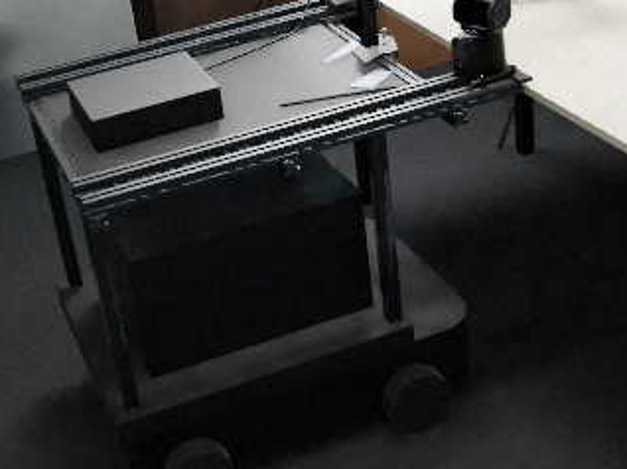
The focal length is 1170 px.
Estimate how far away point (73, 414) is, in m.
2.700
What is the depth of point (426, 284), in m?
2.615
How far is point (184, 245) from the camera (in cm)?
227.4
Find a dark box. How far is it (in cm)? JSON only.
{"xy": [135, 105], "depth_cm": 223.5}
